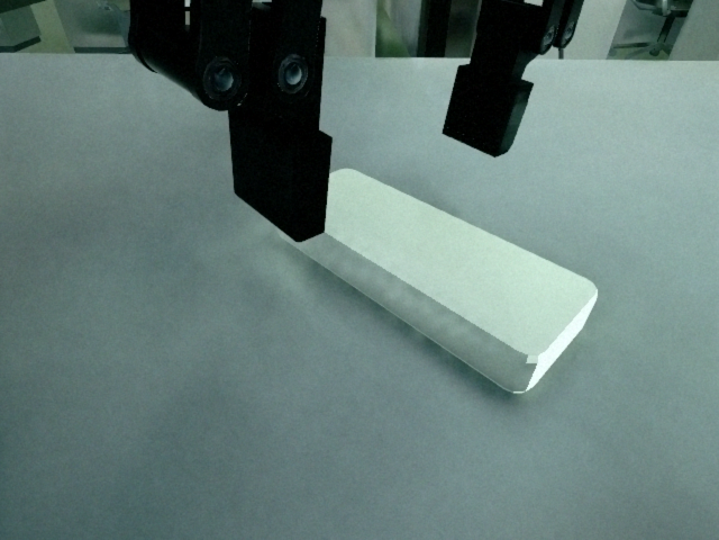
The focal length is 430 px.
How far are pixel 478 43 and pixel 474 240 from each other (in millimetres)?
48

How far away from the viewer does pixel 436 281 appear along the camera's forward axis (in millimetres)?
90

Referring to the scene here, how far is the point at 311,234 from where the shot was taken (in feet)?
0.250

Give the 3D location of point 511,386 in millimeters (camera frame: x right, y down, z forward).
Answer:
(29, 22, 81)

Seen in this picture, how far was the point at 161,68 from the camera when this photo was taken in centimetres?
5.4

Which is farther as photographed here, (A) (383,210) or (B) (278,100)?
(A) (383,210)

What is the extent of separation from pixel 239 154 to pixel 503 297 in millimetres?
57

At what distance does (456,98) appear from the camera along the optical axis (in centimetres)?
11.4

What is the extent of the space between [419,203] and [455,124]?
24 mm

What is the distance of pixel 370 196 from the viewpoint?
118mm

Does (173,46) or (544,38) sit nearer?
(173,46)

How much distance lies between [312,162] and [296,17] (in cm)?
2.0

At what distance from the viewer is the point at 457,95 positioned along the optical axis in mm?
114

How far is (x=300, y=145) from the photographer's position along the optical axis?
6.3 cm

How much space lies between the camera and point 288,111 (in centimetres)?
6.3

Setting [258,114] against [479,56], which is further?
[479,56]

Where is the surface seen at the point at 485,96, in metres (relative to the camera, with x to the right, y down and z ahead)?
(0.032, -0.044, 0.108)

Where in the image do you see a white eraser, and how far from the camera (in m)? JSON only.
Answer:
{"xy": [408, 268], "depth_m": 0.093}
